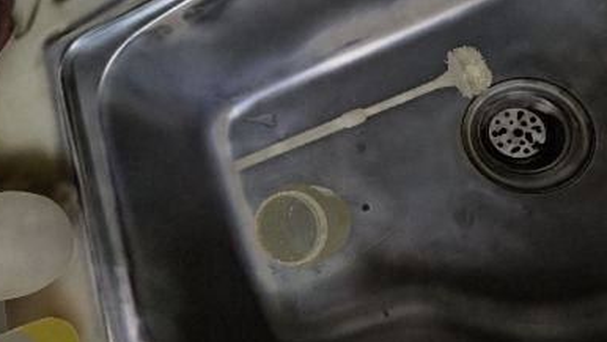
Order pixel x=128, y=215 and the sink drain strainer at pixel x=537, y=164 by distance to the camera: which is closest?
pixel x=128, y=215
How far does pixel x=142, y=128 lie from the point of view of this shot? Measure in centimetres.
about 37.4 cm
From where this photo was taken, how far away is the white rounded utensil at pixel x=30, y=238? Measure in centimetres.
about 27.9 cm
Which one is more in the foreground, pixel x=532, y=128 or pixel x=62, y=125?
pixel x=62, y=125
Tell me the distance from the camera to pixel x=143, y=177. Measure in centimetres.
about 35.4 cm
